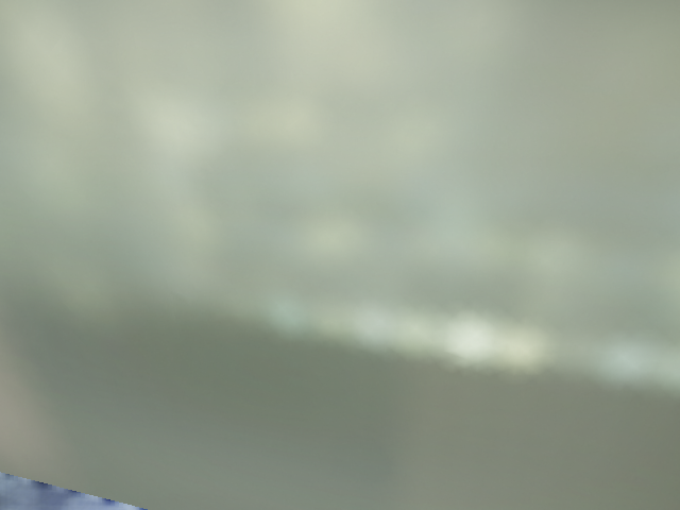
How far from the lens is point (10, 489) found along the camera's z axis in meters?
1.599

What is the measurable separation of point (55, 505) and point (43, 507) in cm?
3.9

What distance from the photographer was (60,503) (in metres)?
1.551

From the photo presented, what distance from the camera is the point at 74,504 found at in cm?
154.7

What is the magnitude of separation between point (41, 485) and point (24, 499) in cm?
6.1

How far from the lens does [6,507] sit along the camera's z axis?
1.541m

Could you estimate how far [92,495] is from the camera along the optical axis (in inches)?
61.91

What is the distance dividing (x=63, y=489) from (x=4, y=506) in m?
0.174

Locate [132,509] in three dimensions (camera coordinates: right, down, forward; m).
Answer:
(-0.681, 0.835, 1.527)

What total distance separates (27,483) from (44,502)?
0.389ft

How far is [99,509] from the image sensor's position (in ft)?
5.015

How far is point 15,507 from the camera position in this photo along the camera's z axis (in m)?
1.541

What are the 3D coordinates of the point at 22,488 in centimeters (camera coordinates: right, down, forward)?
(-109.2, 80.3, 160.2)

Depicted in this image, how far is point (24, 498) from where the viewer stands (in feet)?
5.141

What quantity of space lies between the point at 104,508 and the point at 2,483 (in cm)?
40.9

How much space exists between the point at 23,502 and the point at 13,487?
0.293 feet

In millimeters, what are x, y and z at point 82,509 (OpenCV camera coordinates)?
(-847, 837, 1530)

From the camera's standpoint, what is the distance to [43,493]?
1.583 metres
